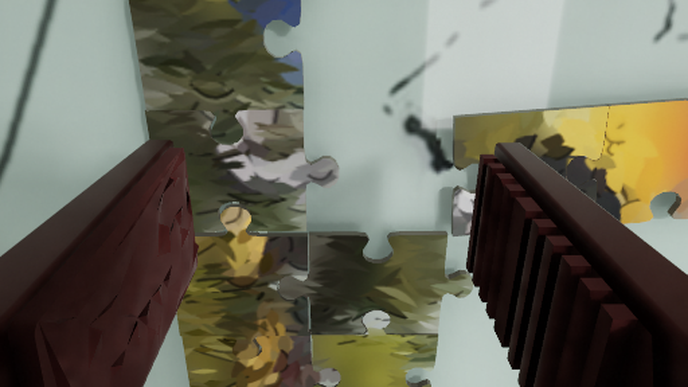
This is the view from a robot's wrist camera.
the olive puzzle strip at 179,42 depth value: 9.6 centimetres
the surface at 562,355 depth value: 5.0 centimetres
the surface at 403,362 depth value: 13.0 centimetres
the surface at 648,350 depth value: 4.0 centimetres
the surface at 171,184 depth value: 6.9 centimetres
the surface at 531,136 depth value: 10.6 centimetres
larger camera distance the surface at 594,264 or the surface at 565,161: the surface at 565,161
